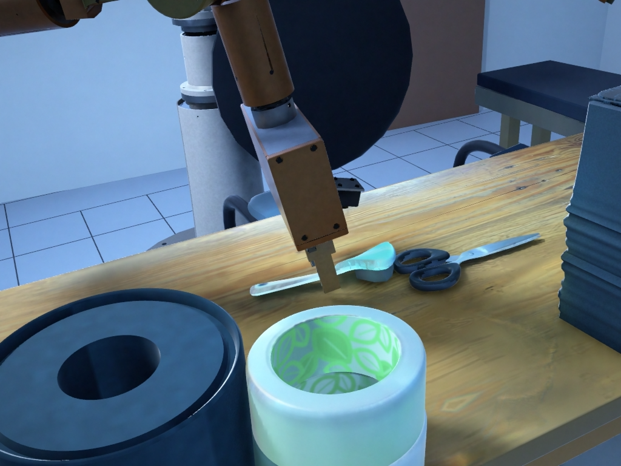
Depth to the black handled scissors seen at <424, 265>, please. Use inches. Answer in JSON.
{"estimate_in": 24.1}
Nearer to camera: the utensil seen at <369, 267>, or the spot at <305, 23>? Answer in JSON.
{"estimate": "utensil seen at <369, 267>"}
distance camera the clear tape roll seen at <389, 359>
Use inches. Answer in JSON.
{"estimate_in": 15.6}
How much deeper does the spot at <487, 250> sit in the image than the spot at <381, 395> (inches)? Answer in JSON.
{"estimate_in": 11.7}
